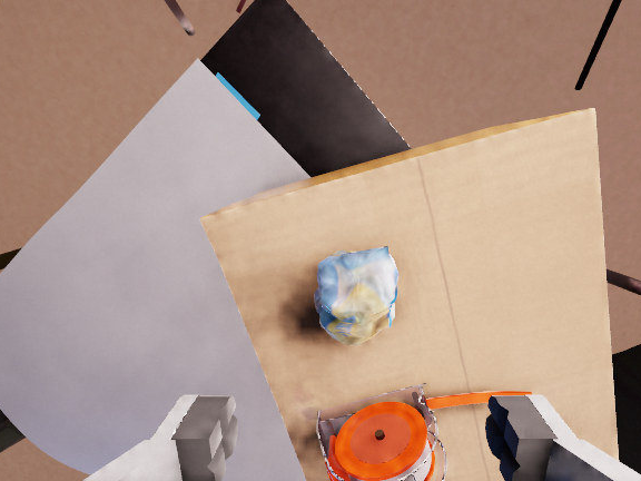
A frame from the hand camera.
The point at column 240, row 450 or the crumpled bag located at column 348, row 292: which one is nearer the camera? the crumpled bag located at column 348, row 292
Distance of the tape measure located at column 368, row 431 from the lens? roughly 190 millimetres
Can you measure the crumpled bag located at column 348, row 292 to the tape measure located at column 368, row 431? roughly 98 millimetres
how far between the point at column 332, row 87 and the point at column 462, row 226 roughly 176 millimetres
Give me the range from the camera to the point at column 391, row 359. roughly 203 millimetres
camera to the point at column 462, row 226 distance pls roughly 176 millimetres
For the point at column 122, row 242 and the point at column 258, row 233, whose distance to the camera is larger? the point at column 122, row 242
